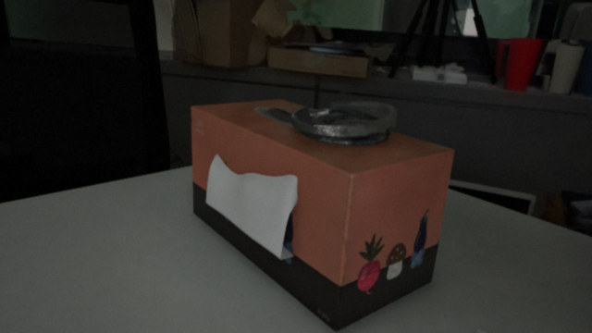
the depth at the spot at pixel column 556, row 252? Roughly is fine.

Maybe 44 cm.

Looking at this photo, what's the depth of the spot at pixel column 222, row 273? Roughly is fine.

About 37 cm from the camera.

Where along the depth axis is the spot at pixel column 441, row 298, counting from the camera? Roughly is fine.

The spot at pixel column 441, row 298 sits about 36 cm away.

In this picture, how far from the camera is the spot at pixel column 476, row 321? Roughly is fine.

Maybe 33 cm.

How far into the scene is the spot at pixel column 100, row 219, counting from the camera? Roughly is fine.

Looks like 46 cm.

